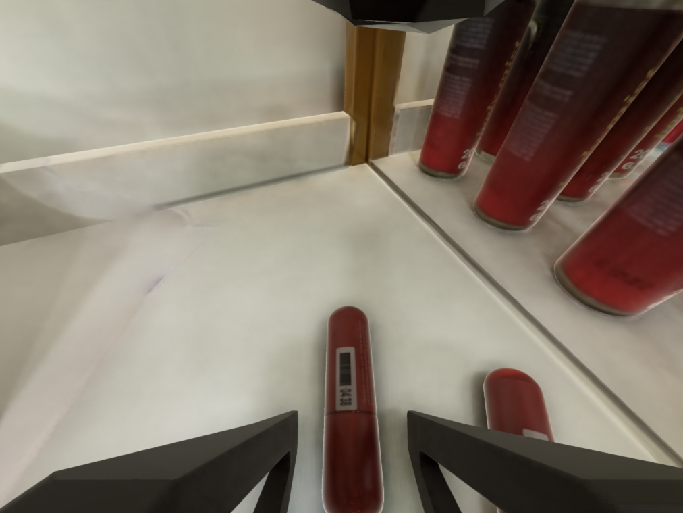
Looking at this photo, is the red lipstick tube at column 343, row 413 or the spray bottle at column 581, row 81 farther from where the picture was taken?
spray bottle

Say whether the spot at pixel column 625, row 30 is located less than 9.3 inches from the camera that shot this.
yes

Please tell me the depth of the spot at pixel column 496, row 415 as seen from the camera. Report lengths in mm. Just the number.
99

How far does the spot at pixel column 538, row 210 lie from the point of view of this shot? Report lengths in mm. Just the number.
176

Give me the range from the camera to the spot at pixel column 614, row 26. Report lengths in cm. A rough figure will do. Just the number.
11

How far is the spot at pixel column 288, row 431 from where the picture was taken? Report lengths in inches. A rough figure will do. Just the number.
3

